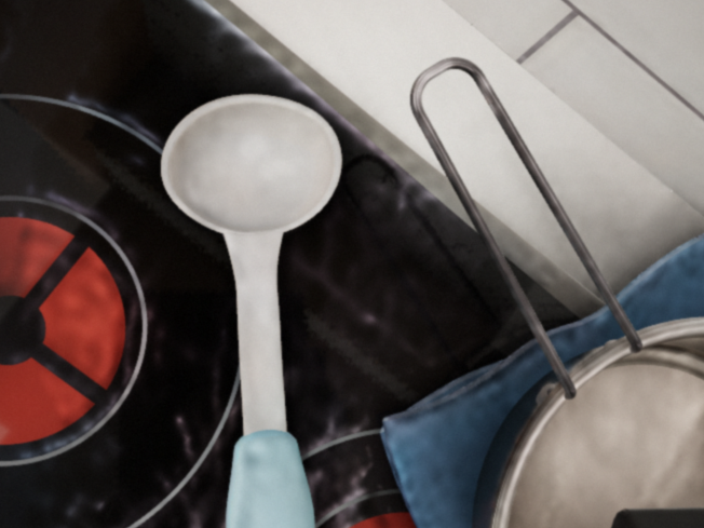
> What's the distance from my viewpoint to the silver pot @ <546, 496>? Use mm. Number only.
194
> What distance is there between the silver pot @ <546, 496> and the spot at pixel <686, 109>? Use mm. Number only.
94
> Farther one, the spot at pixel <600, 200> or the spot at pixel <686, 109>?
spot at pixel <600, 200>
